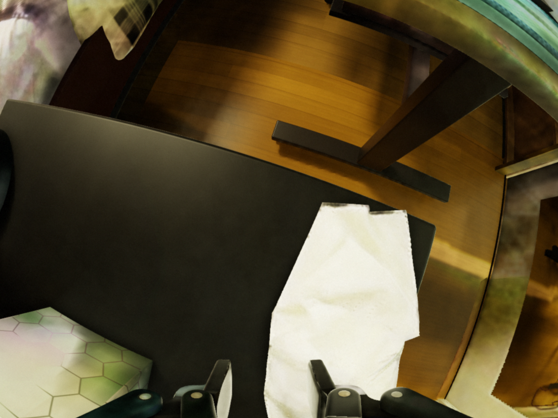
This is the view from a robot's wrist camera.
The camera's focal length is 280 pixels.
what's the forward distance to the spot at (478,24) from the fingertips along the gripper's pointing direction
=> The forward distance from the fingertips along the tool axis to the spot at (478,24) is 0.4 inches.
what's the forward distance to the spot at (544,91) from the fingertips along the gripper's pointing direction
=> The forward distance from the fingertips along the tool axis to the spot at (544,91) is 0.8 inches.
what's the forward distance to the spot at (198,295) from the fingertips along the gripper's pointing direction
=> The forward distance from the fingertips along the tool axis to the spot at (198,295) is 2.3 inches.
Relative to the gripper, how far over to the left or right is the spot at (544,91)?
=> The left/right displacement of the spot at (544,91) relative to the tool tip is 11.3 inches to the right.
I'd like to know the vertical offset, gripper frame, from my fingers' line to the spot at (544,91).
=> Aligning the fingers with the spot at (544,91), as seen in the wrist camera, takes a vertical move of 8.8 inches up.
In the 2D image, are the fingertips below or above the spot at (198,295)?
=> In the 2D image, the fingertips are below the spot at (198,295).
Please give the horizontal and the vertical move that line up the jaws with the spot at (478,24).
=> Before approaching the spot at (478,24), the arm must first move 7.6 inches to the right and 10.5 inches up.
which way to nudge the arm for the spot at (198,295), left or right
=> Horizontally, the spot at (198,295) is offset from the gripper to the left.
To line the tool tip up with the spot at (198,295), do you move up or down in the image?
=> Aiming the end effector at the spot at (198,295) requires, in the camera image, a move up.
